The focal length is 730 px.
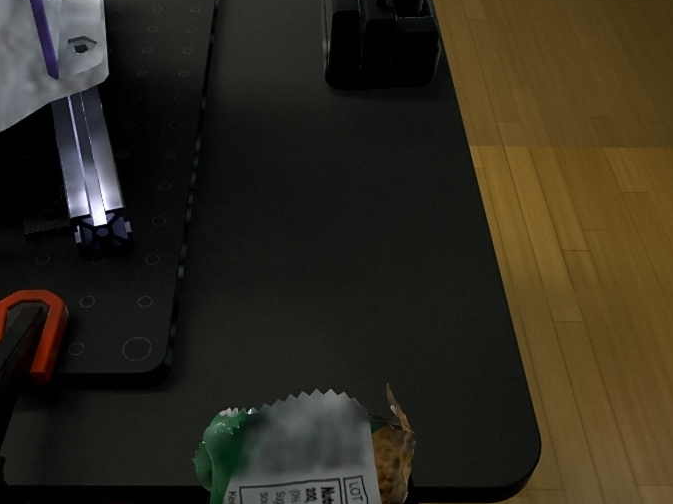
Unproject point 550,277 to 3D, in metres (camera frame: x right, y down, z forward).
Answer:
(0.414, 0.050, 1.443)

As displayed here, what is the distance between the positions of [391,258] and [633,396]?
1052 millimetres

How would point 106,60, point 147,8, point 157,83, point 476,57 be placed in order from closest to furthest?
1. point 106,60
2. point 157,83
3. point 147,8
4. point 476,57

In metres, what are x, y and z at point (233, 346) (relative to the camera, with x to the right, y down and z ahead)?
(-0.046, 0.042, 0.322)

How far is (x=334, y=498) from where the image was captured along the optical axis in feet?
0.481

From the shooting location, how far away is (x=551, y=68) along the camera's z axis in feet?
6.333

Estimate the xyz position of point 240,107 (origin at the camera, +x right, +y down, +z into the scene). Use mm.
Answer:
(-58, -87, 442)

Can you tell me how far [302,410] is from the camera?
145 mm

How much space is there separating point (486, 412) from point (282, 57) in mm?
279

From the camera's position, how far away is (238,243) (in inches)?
14.38

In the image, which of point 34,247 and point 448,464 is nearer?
point 448,464

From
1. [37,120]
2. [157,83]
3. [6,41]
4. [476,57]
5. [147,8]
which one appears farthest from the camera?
[476,57]

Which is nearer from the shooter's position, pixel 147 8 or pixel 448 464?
pixel 448 464

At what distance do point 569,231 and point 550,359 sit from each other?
0.334 m

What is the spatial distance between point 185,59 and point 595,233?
49.10 inches

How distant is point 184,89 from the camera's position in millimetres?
431

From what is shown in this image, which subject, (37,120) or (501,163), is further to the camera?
(501,163)

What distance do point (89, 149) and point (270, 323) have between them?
0.129 metres

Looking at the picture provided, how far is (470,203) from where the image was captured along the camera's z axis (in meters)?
0.393

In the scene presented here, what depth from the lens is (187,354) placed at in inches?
12.52

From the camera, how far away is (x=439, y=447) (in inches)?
11.57

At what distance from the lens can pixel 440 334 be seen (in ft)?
1.092

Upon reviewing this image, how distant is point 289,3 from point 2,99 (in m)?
0.258
